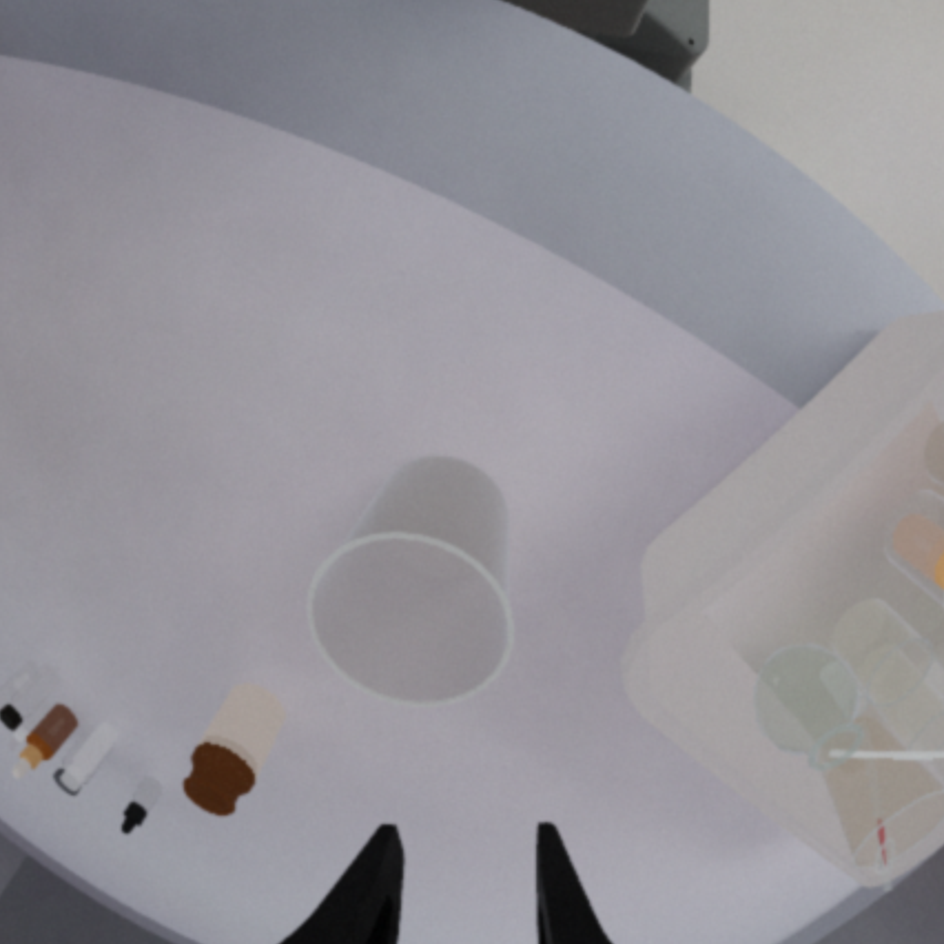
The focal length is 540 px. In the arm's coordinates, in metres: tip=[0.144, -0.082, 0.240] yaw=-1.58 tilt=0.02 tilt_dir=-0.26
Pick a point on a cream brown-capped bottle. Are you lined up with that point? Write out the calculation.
Cream brown-capped bottle: at (262, 721)
Going straight down, the gripper lands at: (494, 516)
Error right in the image ≈ -0.144 m
Error up in the image ≈ -0.128 m
Image right, in the arm's axes = (cos(yaw), sin(yaw)) = (cos(-1.58), sin(-1.58)) = (-0.009, -1.000)
Image up, in the arm's axes = (-sin(yaw), cos(yaw)) = (1.000, -0.009)
Move = error right × image right + error up × image up = -0.144 × (-0.009, -1.000) + (-0.128) × (1.000, -0.009) = (-0.127, 0.145) m
New position = tip + move = (0.144, -0.082) + (-0.127, 0.145) = (0.017, 0.063) m
Length of the move = √((-0.127)² + 0.145²) = 0.193 m
Lined up (within 0.02 m)? 0.193 ≥ 0.02, so no
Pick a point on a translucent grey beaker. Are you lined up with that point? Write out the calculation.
Translucent grey beaker: at (439, 561)
Going straight down, the gripper lands at: (494, 516)
Error right in the image ≈ -0.029 m
Error up in the image ≈ -0.026 m
Image right, in the arm's axes = (cos(yaw), sin(yaw)) = (cos(-1.58), sin(-1.58)) = (-0.009, -1.000)
Image up, in the arm's axes = (-sin(yaw), cos(yaw)) = (1.000, -0.009)
Move = error right × image right + error up × image up = -0.029 × (-0.009, -1.000) + (-0.026) × (1.000, -0.009) = (-0.026, 0.029) m
New position = tip + move = (0.144, -0.082) + (-0.026, 0.029) = (0.118, -0.053) m
Length of the move = √((-0.026)² + 0.029²) = 0.039 m
Lined up (within 0.02 m)? 0.039 ≥ 0.02, so no
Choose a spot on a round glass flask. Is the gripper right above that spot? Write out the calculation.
Round glass flask: at (821, 710)
Going straight down, the gripper lands at: (494, 516)
Error right in the image ≈ 0.167 m
Error up in the image ≈ -0.086 m
Image right, in the arm's axes = (cos(yaw), sin(yaw)) = (cos(-1.58), sin(-1.58)) = (-0.009, -1.000)
Image up, in the arm's axes = (-sin(yaw), cos(yaw)) = (1.000, -0.009)
Move = error right × image right + error up × image up = 0.167 × (-0.009, -1.000) + (-0.086) × (1.000, -0.009) = (-0.088, -0.166) m
New position = tip + move = (0.144, -0.082) + (-0.088, -0.166) = (0.056, -0.248) m
Length of the move = √((-0.088)² + (-0.166)²) = 0.188 m
Lined up (within 0.02 m)? 0.188 ≥ 0.02, so no
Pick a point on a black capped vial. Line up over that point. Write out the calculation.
Black capped vial: at (23, 708)
Going straight down, the gripper lands at: (494, 516)
Error right in the image ≈ -0.370 m
Error up in the image ≈ -0.151 m
Image right, in the arm's axes = (cos(yaw), sin(yaw)) = (cos(-1.58), sin(-1.58)) = (-0.009, -1.000)
Image up, in the arm's axes = (-sin(yaw), cos(yaw)) = (1.000, -0.009)
Move = error right × image right + error up × image up = -0.370 × (-0.009, -1.000) + (-0.151) × (1.000, -0.009) = (-0.148, 0.371) m
New position = tip + move = (0.144, -0.082) + (-0.148, 0.371) = (-0.004, 0.289) m
Length of the move = √((-0.148)² + 0.371²) = 0.399 m
Already lined up (within 0.02 m)? 0.399 ≥ 0.02, so no
